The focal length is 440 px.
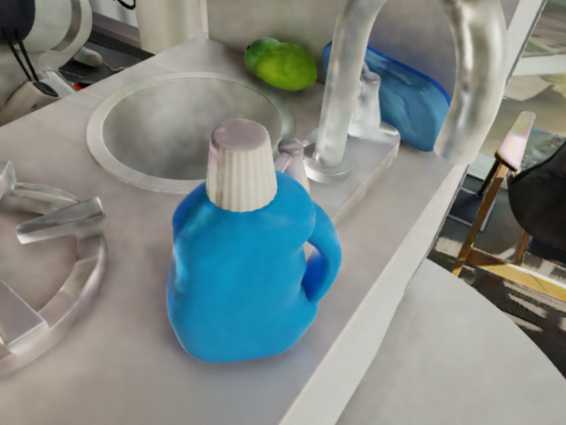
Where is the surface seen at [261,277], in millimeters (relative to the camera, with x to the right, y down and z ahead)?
(-8, 25, 166)

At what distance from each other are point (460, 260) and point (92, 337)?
5.243 feet

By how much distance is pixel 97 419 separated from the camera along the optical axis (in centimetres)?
19.7

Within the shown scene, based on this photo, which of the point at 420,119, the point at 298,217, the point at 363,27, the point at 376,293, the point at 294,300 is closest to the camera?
the point at 298,217

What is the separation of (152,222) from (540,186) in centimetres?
130.1

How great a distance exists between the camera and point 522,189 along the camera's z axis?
1.36 metres

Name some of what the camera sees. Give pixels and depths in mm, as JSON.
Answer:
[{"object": "lounge chair", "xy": [547, 217], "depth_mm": 1400}, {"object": "green toy", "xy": [294, 67], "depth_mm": 378}, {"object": "blue soap bottle", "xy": [218, 295], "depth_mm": 169}]

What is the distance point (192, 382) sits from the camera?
21.1 cm

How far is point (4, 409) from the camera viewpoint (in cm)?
19.8

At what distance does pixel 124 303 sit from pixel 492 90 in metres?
0.21

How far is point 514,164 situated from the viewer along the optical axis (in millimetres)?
1355

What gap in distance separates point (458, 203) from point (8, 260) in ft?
6.74

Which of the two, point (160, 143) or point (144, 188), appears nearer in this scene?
point (144, 188)

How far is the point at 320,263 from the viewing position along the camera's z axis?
19.0 cm

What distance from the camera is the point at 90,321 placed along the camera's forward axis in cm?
23.0

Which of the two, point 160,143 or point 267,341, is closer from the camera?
point 267,341

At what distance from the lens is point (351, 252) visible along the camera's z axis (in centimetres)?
27.3

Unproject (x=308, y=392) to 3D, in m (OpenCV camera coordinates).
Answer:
(0.014, 0.098, 0.238)
